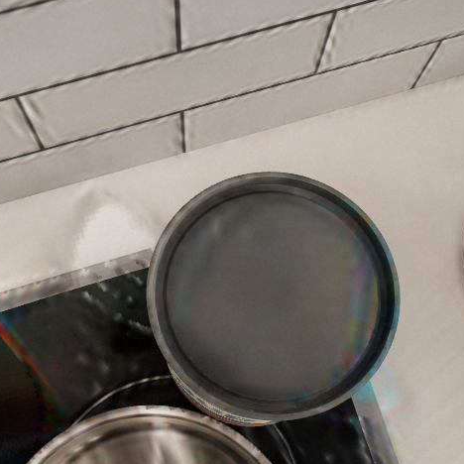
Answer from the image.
- the soup can at pixel [268, 335] depth value: 6.7in
- the soup can at pixel [268, 335] width estimate: 2.5in
